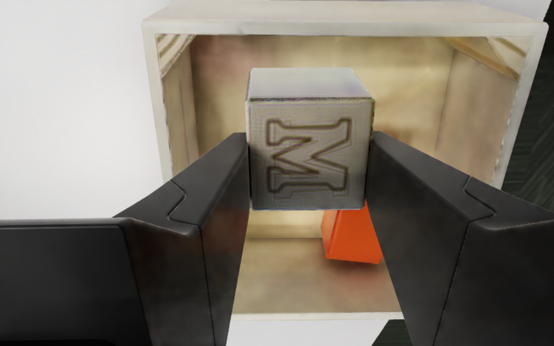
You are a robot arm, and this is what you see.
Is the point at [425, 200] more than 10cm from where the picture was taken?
no
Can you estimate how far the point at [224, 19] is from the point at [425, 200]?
9.3cm
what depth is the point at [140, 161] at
22.6cm
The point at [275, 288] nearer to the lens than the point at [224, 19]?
no
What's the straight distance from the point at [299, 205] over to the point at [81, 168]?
16.2cm
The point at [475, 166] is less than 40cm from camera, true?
yes
